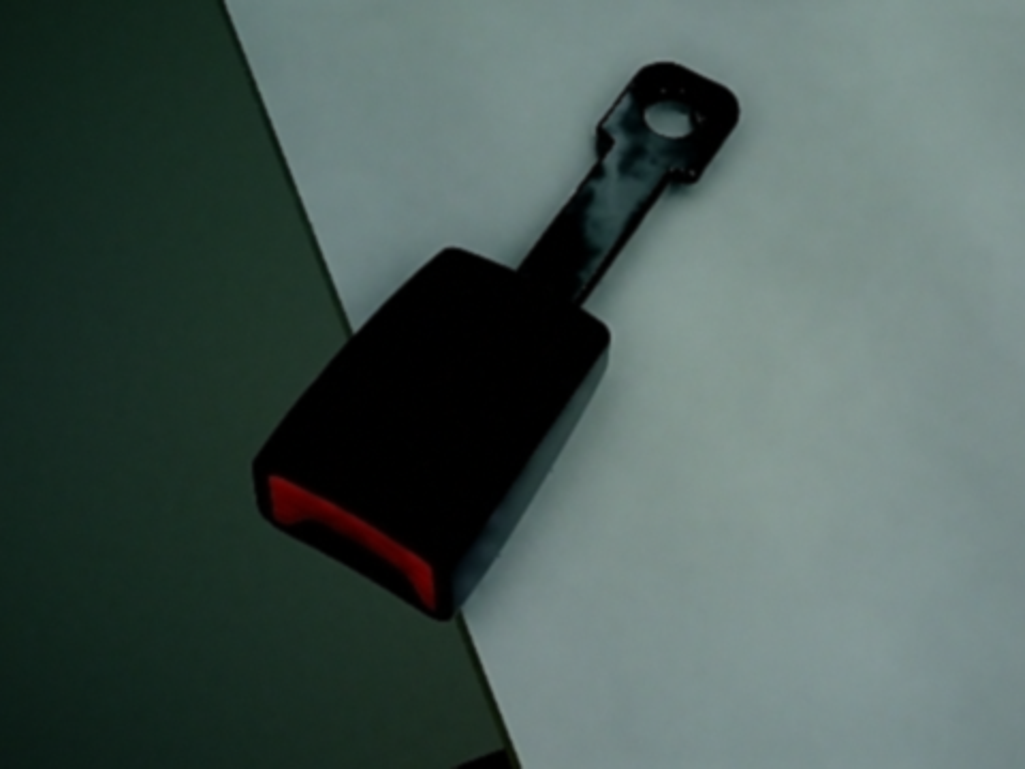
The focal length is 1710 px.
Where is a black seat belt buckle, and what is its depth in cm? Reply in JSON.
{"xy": [374, 458], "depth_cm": 35.3}
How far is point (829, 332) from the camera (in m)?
0.407
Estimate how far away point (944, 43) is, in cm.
44.7
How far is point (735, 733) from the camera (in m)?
0.362
